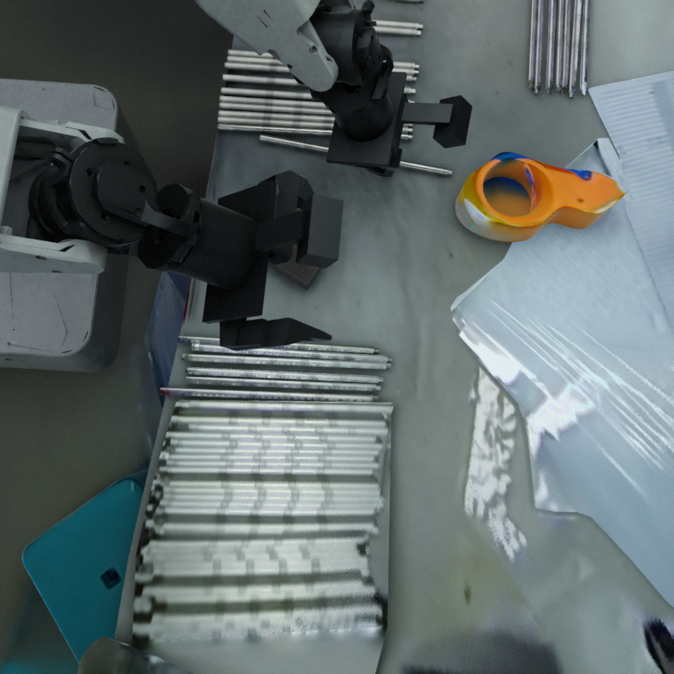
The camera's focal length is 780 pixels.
Estimate depth: the metal rod at (282, 81). Report lengths in centimetres. Roughly is fine. Format: JSON
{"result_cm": 92}

Find the distance between the point at (223, 438) and the camera. Report lengths in centimetres. Roughly is fine. Format: JSON
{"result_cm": 83}

quick check: the point at (60, 108) or the point at (283, 455) closer to cam? Format: JSON
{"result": "point at (283, 455)"}

Let me know the depth of the point at (336, 567). Report lengths in centimetres. Roughly is fine. Format: JSON
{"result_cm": 80}

distance camera the point at (135, 603)
Report lengths in centimetres. Roughly is fine. Format: JSON
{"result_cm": 79}

If I'm looking through this camera, how far away is the point at (297, 540), in centimetres? Roughly is fine. Format: JSON
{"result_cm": 81}

Compute the depth of the point at (391, 361) in camera coordinates. Report lengths in centimetres. Roughly is fine. Format: JSON
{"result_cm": 87}

